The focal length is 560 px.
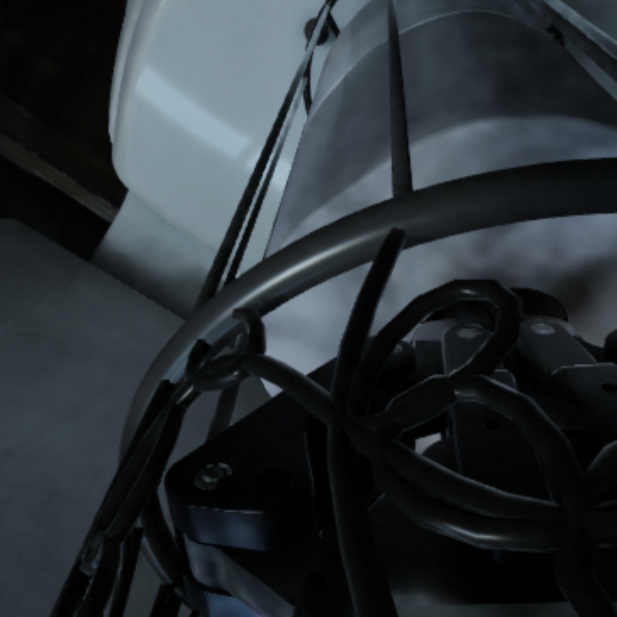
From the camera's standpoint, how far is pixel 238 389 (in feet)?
0.580

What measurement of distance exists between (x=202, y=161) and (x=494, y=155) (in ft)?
1.123

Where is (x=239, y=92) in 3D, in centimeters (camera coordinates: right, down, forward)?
(-4.5, -15.1, 39.4)

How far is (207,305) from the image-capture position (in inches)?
3.11

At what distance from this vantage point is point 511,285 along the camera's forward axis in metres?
0.141

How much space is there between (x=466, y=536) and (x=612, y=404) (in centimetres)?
6.8

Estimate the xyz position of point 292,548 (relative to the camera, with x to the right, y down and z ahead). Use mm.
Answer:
(-2, 36, 86)

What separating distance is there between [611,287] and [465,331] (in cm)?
4.7

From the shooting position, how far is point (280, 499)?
8.3 centimetres

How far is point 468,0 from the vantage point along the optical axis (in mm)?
216

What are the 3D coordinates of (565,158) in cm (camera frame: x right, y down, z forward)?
(5.7, -3.3, 11.8)

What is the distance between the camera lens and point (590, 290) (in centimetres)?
14.0

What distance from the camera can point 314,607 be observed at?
0.070m

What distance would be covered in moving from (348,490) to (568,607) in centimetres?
4.3

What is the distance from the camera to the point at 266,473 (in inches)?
3.51

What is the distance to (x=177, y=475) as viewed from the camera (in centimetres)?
9.1
